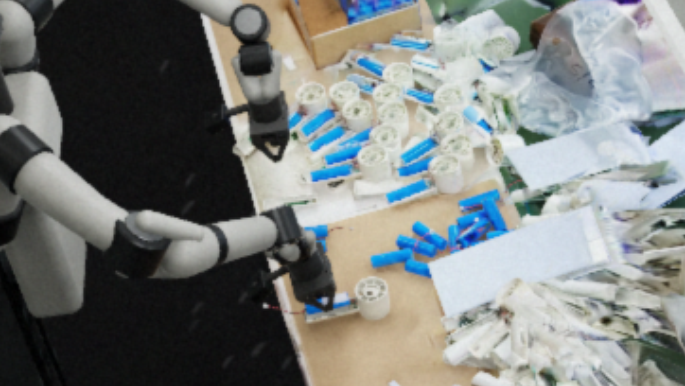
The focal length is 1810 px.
**Range to point (631, 214) in m? Leave out the unit.**
3.06

**How much distance lies between point (631, 214) and point (636, 290), point to point in m? Leave out the unit.**
0.16

**how far away is point (438, 352) from the camera in this shot
[m] Leave out the unit.**
2.99

**Which one is closer up, point (600, 254) or point (335, 42)?**
point (600, 254)

**Work out how far point (636, 290) is from the camera's viewpoint. [m] Leave out the unit.**
2.95

**Let me check the distance from point (600, 254) to point (335, 42). [m] Leave out the unit.**
0.79

